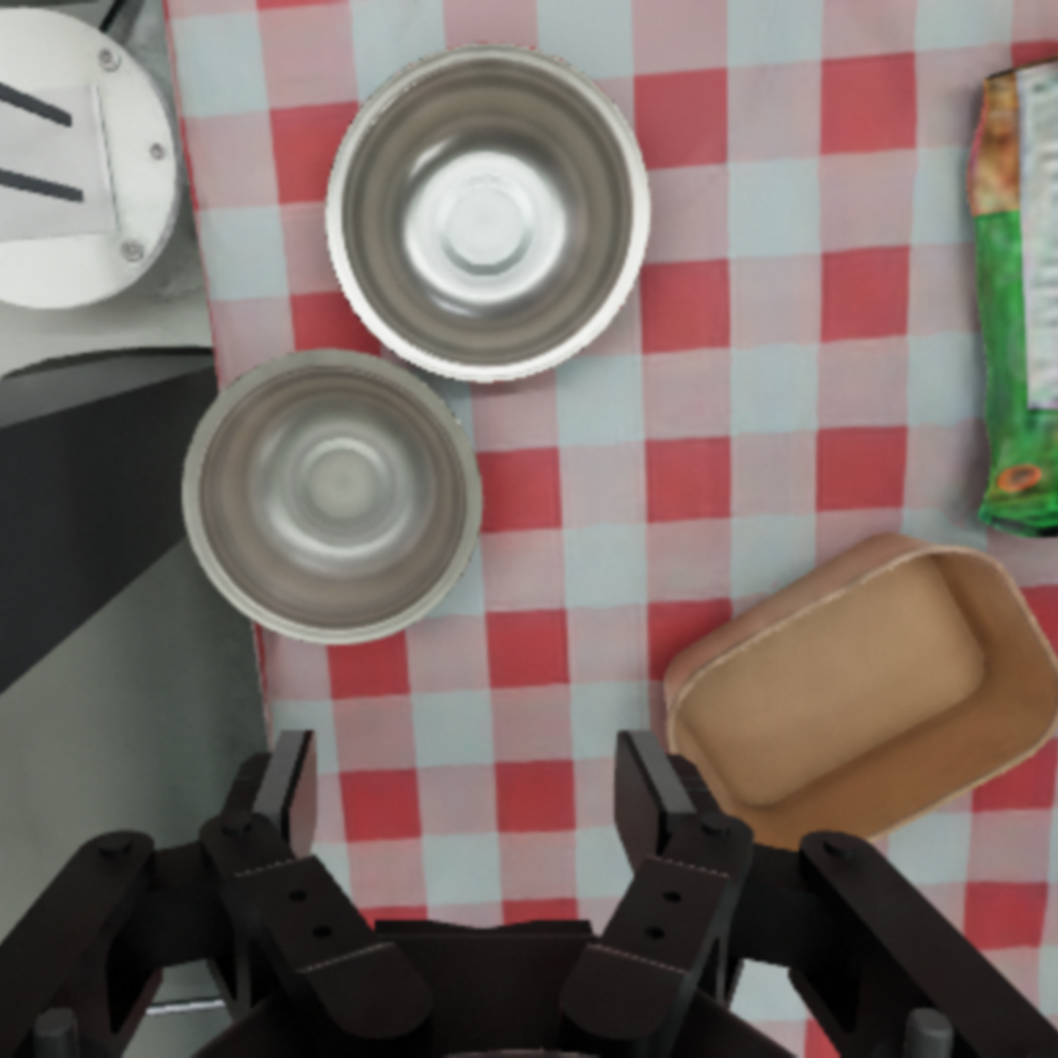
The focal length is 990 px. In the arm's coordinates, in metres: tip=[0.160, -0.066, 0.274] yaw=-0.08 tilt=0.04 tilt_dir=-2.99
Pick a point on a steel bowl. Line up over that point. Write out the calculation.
Steel bowl: at (370, 483)
Where the gripper would land: (469, 520)
Error right in the image ~ -0.048 m
Error up in the image ~ 0.009 m
Image right, in the arm's axes = (cos(yaw), sin(yaw)) = (cos(-0.08), sin(-0.08)) = (0.997, -0.080)
Image up, in the arm's axes = (-sin(yaw), cos(yaw)) = (0.080, 0.997)
Move = error right * image right + error up * image up = -0.048 * (0.997, -0.080) + 0.009 * (0.080, 0.997) = (-0.047, 0.013) m
New position = tip + move = (0.160, -0.066) + (-0.047, 0.013) = (0.113, -0.053) m
Length of the move = sqrt((-0.047)**2 + 0.013**2) = 0.049 m
Already lined up (within 0.02 m)? 0.049 >= 0.02, so no
